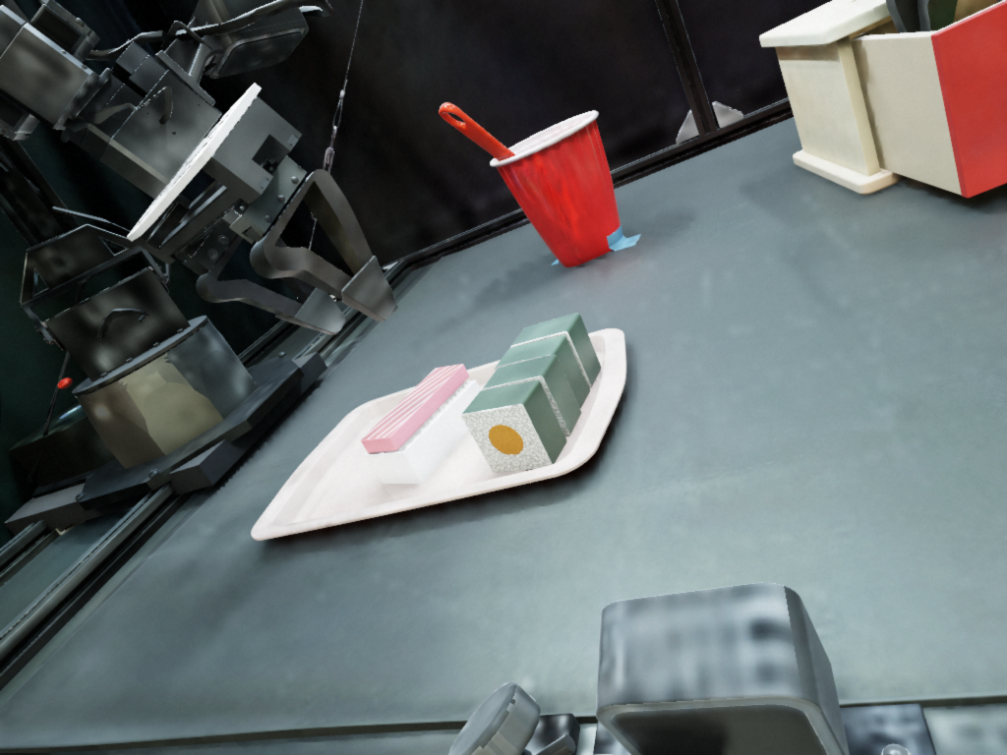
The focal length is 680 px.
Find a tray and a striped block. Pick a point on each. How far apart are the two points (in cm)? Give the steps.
Tray: pixel (341, 479), depth ≈ 42.4 cm
Striped block: pixel (448, 382), depth ≈ 39.9 cm
Difference across the image ≈ 9.2 cm
Depth difference = 42.4 − 39.9 = 2.5 cm
Distance = √(difference across the image² + depth difference²) = √(9.2² + 2.5²) = 9.5 cm
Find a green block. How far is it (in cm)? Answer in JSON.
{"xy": [558, 344], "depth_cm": 35.7}
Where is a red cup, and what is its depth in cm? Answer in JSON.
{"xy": [578, 222], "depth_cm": 58.5}
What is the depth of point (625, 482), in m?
0.294
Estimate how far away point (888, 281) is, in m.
0.344
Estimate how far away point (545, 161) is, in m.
0.557
